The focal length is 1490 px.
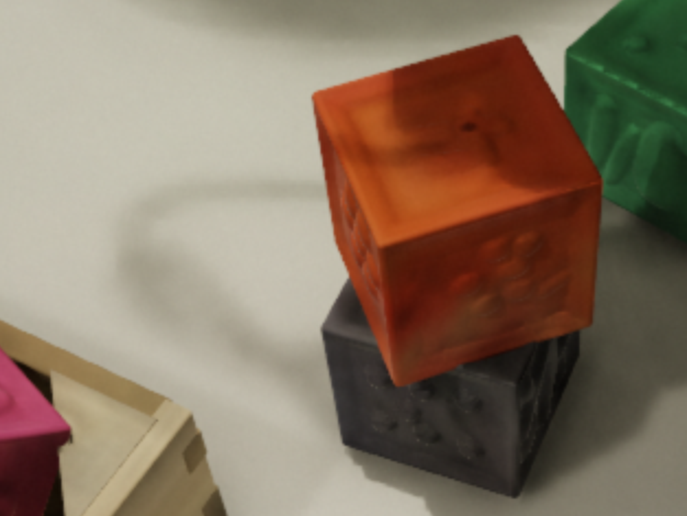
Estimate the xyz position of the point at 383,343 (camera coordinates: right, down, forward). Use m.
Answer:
(0.010, 0.021, 0.372)

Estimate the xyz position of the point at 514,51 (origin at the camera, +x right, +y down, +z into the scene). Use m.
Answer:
(0.042, -0.050, 0.364)

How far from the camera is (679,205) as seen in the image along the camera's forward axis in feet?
1.479

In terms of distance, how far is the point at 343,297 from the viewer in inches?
15.22

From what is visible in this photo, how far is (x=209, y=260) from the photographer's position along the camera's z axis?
1.552 feet

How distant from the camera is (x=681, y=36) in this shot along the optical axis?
0.439 meters

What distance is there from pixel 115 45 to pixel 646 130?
0.202m

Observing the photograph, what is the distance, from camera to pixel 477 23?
1.750 ft

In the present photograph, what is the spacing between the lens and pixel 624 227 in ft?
1.528

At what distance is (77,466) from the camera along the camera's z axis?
364mm

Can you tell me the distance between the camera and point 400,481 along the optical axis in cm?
41.3
